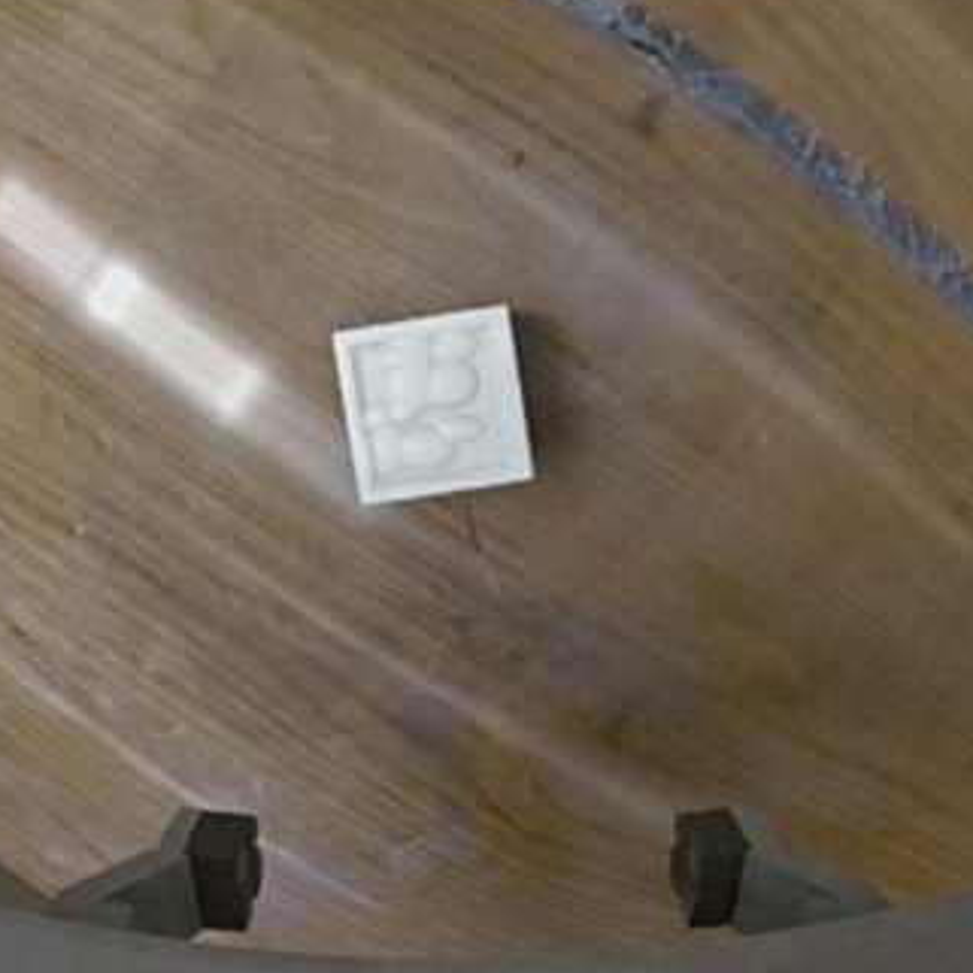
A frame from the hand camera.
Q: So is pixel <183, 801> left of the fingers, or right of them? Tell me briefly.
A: Left, judging by the image.
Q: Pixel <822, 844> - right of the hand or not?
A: Yes.
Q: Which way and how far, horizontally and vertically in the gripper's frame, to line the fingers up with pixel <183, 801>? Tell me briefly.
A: Shift 120 mm to the left and 107 mm down.
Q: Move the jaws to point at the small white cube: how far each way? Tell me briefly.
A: 1 mm to the left and 64 mm up.
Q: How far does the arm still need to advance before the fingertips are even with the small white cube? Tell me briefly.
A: Estimated 115 mm.
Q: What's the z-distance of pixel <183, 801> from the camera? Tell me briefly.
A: It's about 317 mm away.
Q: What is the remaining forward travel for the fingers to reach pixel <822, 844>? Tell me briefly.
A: Around 172 mm to go.
